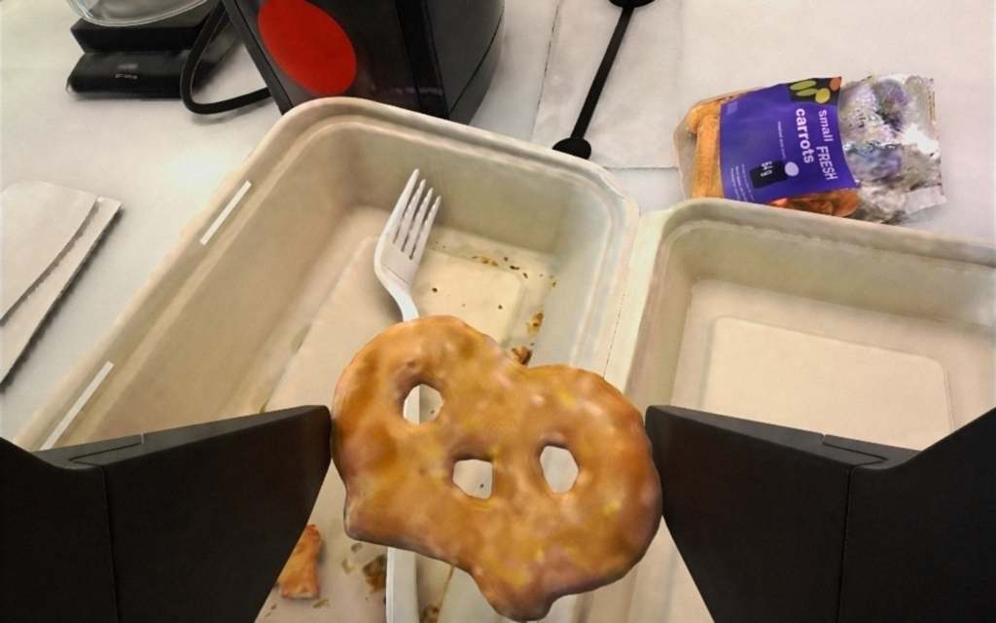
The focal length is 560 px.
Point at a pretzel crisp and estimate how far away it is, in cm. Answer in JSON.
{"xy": [377, 456], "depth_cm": 9.8}
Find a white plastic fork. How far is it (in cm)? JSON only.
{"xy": [392, 265], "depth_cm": 23.8}
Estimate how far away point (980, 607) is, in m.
0.038
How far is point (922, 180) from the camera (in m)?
0.256
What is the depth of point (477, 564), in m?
0.091
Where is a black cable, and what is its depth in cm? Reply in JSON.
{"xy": [218, 8], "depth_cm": 38.0}
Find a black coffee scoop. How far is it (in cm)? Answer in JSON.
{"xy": [584, 146], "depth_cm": 30.2}
